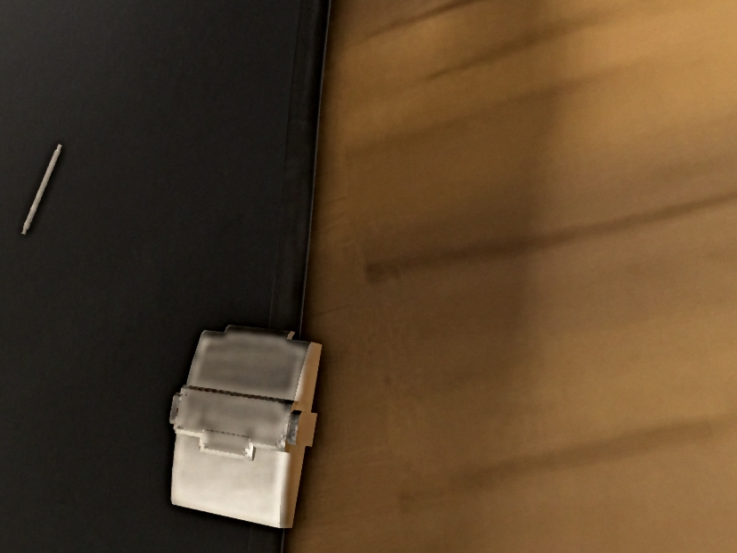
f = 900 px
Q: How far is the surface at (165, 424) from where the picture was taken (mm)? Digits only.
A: 157
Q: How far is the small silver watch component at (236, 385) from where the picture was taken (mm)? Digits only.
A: 145
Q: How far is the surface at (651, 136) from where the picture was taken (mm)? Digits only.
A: 131
